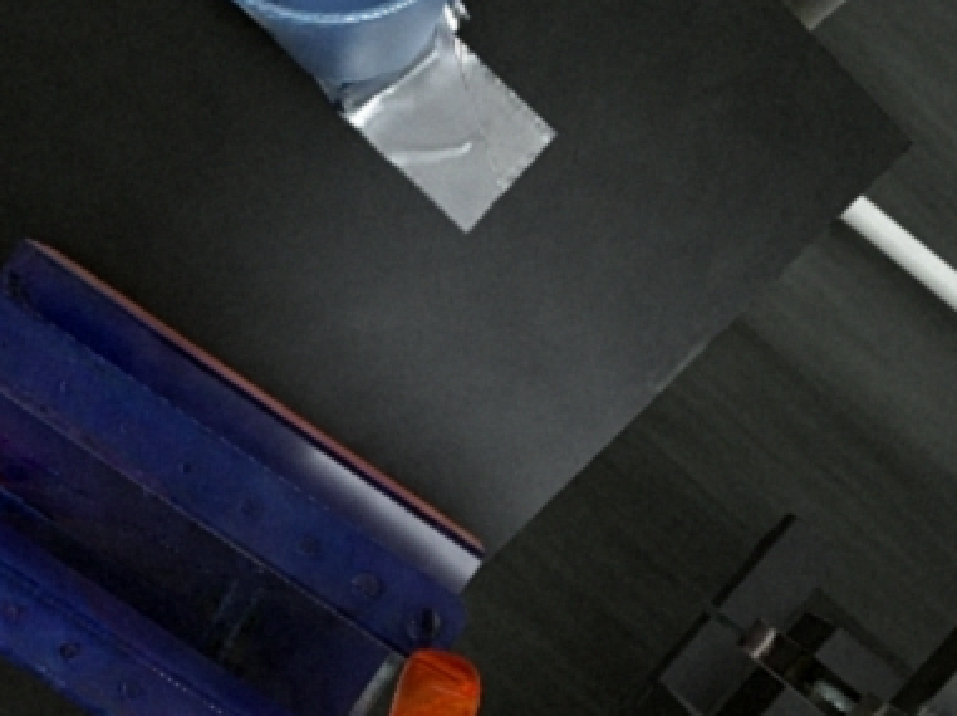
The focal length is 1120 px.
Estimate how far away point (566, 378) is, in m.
0.41
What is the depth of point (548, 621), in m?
1.41
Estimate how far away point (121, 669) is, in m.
0.34
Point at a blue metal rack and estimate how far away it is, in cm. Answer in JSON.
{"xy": [106, 528], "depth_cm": 41.9}
